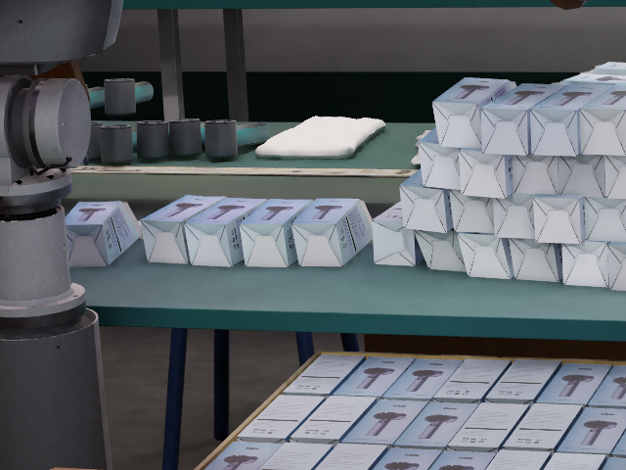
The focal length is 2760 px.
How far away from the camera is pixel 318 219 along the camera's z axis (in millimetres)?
3609

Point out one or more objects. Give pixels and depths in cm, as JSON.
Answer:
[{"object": "grey hand fan", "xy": [121, 149], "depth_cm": 431.3}, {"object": "piled carton", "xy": [497, 127], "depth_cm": 340.0}]

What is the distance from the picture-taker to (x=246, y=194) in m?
4.09

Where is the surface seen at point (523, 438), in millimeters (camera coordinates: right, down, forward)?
(233, 225, 3054)

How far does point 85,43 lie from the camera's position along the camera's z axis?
320.7 cm

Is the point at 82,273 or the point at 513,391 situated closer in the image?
the point at 513,391

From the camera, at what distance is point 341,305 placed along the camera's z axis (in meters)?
3.41

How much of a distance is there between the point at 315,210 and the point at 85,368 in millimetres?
473

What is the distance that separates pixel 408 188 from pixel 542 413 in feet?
1.56

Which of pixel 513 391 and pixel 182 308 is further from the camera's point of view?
pixel 182 308

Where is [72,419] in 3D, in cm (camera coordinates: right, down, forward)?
(-29.0, 22.3, 333.6)

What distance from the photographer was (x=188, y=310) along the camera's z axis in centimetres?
343.2

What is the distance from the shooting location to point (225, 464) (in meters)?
3.03

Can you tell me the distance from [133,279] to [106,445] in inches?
11.01

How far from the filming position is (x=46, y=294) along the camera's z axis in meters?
3.32

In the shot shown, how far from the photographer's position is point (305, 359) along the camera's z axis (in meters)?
4.95

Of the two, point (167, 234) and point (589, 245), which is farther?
point (167, 234)

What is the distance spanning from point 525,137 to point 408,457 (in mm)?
538
